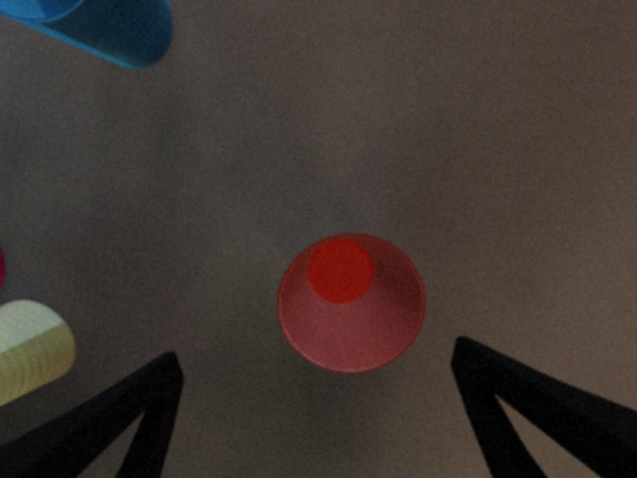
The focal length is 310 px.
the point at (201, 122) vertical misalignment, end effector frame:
Up by 6.7 centimeters
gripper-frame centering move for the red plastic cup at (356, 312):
Right by 3.4 centimeters, down by 5.3 centimeters
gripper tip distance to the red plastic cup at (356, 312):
11.8 centimeters
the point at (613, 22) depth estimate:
19.2 centimeters
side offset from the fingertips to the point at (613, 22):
Right by 18.9 centimeters
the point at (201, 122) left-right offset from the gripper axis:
Left by 7.5 centimeters
